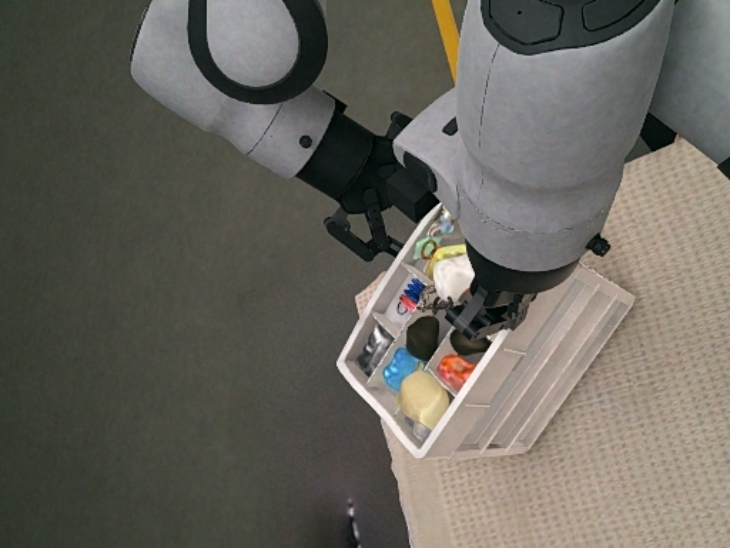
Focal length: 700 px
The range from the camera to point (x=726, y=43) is 29.4cm.
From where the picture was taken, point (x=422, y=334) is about 63.2cm away.
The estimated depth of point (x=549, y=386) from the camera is 72.4cm.
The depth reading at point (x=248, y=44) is 48.5cm.
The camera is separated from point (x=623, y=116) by 28.7cm.
